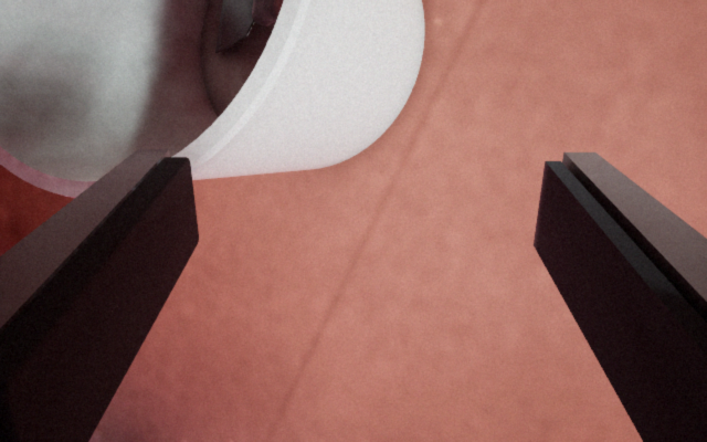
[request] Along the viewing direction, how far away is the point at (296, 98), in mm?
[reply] 260
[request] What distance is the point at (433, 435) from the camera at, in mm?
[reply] 401
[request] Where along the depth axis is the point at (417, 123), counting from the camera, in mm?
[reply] 396
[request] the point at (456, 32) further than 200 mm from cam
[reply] Yes.
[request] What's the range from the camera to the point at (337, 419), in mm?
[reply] 428
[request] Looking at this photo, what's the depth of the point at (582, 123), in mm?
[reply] 356
